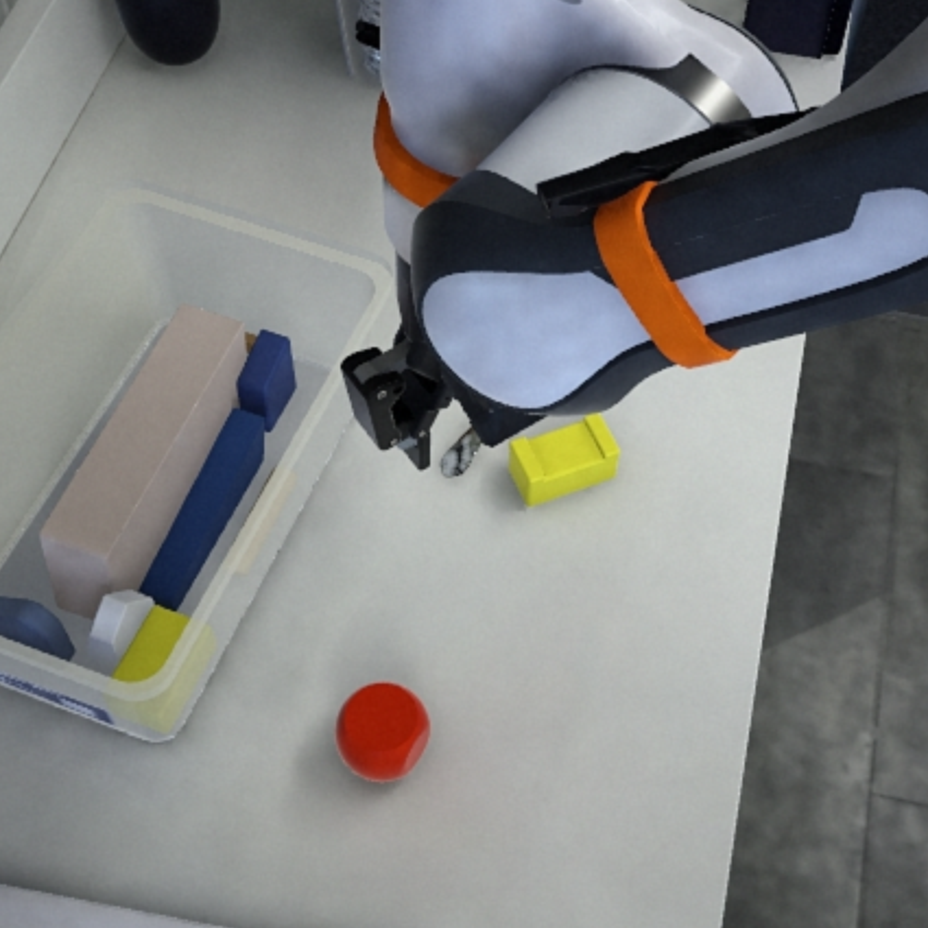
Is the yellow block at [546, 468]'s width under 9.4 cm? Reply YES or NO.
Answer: YES
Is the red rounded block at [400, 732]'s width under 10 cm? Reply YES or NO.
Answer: YES
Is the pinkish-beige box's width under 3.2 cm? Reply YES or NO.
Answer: NO
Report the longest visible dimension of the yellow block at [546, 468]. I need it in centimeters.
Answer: 7.1 cm
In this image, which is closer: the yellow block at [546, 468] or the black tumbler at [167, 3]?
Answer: the yellow block
